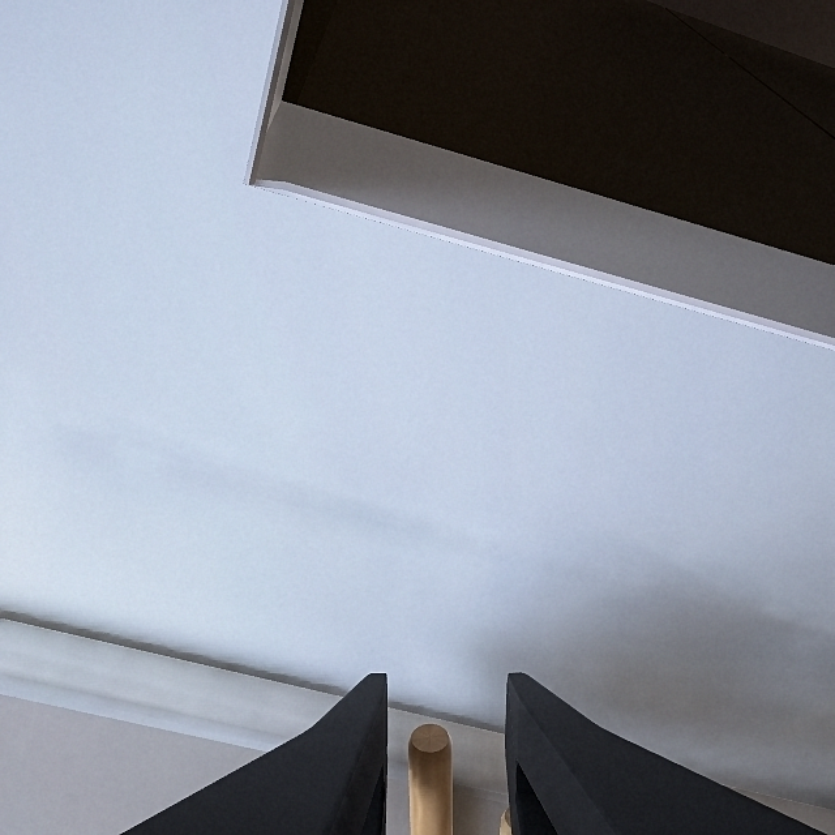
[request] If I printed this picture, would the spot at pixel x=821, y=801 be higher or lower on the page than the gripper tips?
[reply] In the picture, the spot at pixel x=821, y=801 appears lower than the gripper tips.
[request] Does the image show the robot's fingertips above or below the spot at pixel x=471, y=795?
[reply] In the image, the robot's fingertips are above the spot at pixel x=471, y=795.
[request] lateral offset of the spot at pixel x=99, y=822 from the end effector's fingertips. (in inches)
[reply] Maybe 2in to the left.
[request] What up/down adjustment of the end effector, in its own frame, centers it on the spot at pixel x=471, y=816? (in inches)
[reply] Go 1in down.
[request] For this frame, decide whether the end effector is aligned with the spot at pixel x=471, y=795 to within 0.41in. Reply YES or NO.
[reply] NO
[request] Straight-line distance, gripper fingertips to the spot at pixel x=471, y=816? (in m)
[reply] Close to 0.03m.
